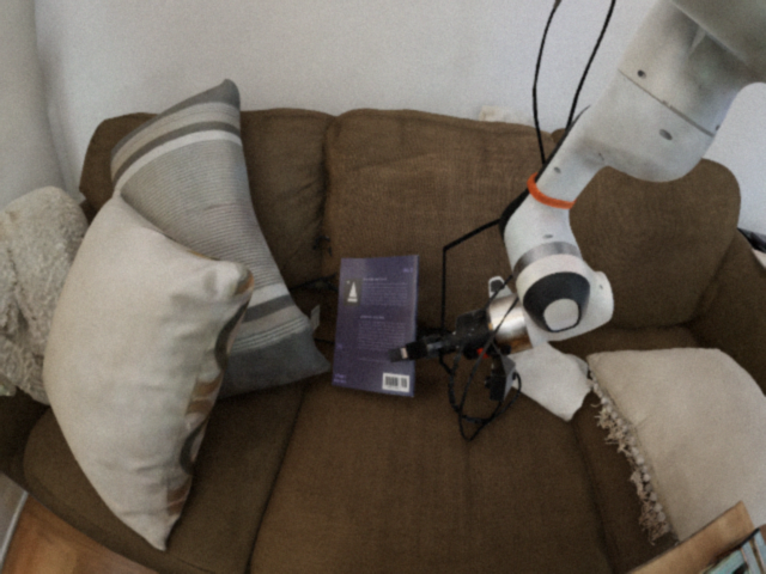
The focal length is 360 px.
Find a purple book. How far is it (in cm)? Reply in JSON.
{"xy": [378, 301], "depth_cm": 62.0}
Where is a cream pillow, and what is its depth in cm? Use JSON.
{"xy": [103, 385], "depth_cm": 34.0}
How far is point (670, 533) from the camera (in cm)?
37.1
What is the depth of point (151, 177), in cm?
56.0
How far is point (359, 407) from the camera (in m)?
0.61
